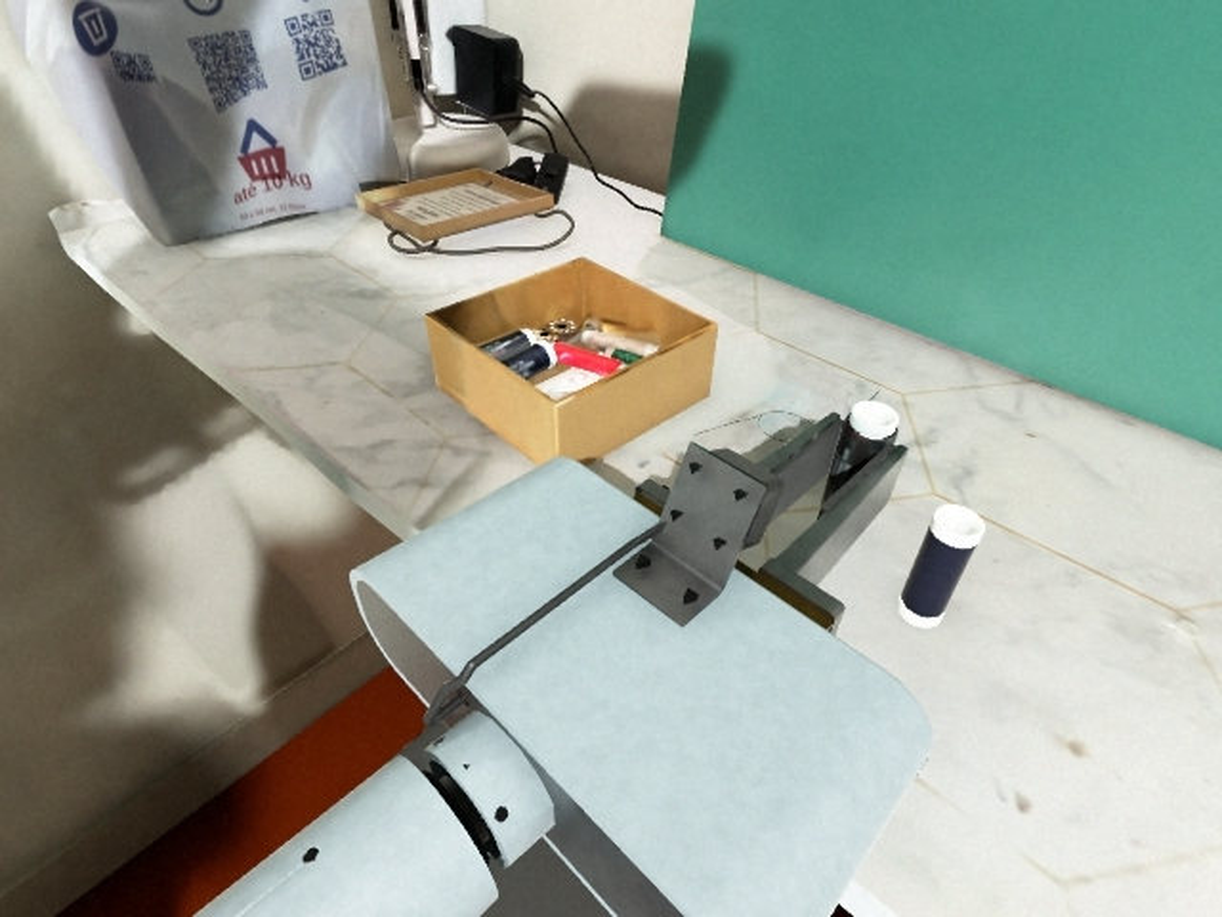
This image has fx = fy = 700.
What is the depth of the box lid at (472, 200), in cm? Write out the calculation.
Real size: about 14.4 cm
Endpoints: (382, 220), (534, 187)
Size in pixels = sqrt((534 - 382)^2 + (220 - 187)^2) = 156 px
Distance from the camera = focal length * real size / size in pixels = 700 * 14.4 / 156 = 64.6 cm
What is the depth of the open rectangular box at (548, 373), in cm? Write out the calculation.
Real size: about 15.4 cm
Endpoints: (462, 405), (704, 317)
Size in pixels = sqrt((704 - 462)^2 + (405 - 317)^2) = 258 px
Distance from the camera = focal length * real size / size in pixels = 700 * 15.4 / 258 = 41.8 cm
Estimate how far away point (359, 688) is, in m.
1.200
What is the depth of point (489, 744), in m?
0.174
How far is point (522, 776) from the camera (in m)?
0.171
